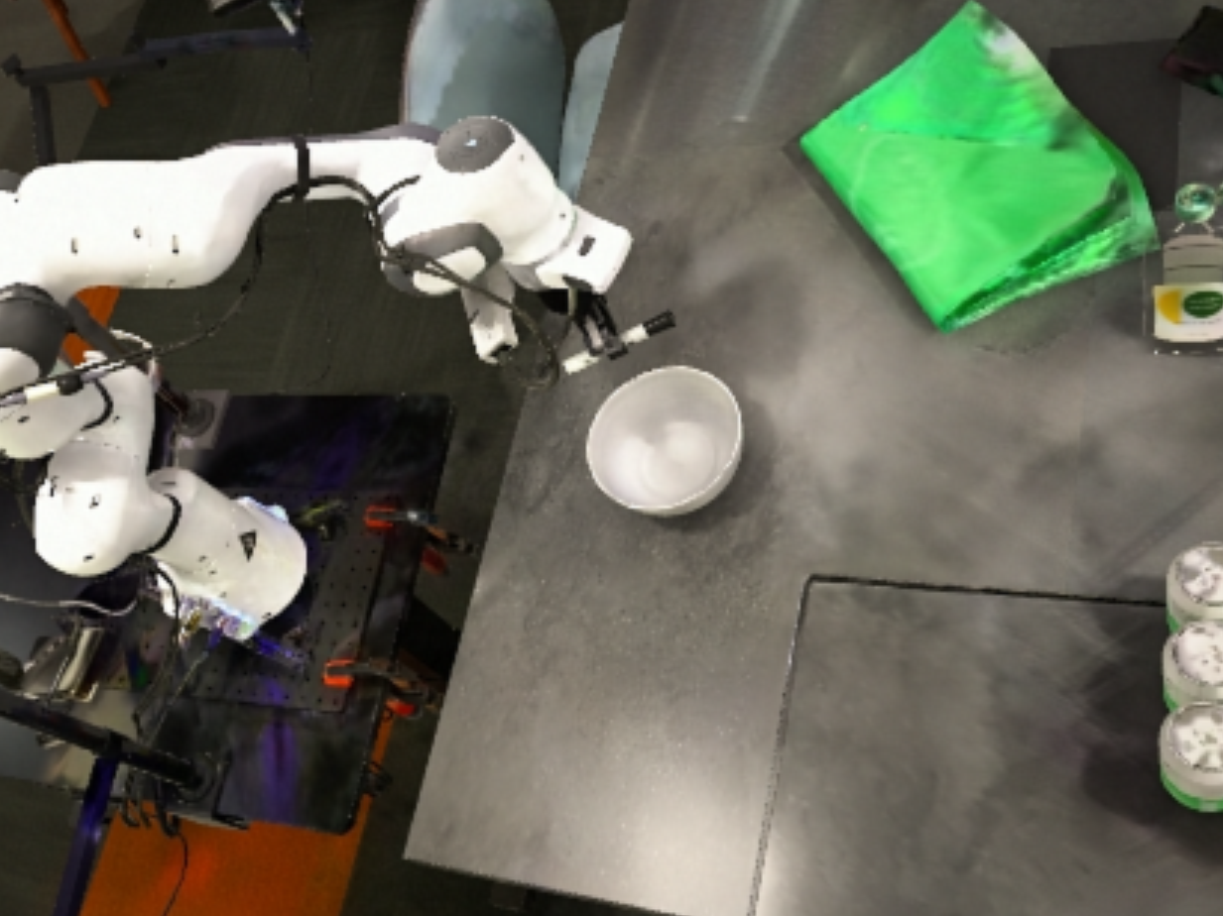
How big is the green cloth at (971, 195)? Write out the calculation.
True size ~ 24.6 cm
Edge pixels: (891, 261), (1076, 110)
Size in pixels = sqrt((1076 - 891)**2 + (261 - 110)**2) = 239 px
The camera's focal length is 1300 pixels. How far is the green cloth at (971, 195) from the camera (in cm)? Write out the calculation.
Depth = focal length * true size / size in pixels = 1300 * 24.6 / 239 = 133.8 cm
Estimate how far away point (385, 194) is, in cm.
121.7
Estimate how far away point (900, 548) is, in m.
1.298
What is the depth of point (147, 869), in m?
2.709
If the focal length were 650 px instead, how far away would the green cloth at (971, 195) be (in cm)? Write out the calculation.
Depth = focal length * true size / size in pixels = 650 * 24.6 / 239 = 66.9 cm
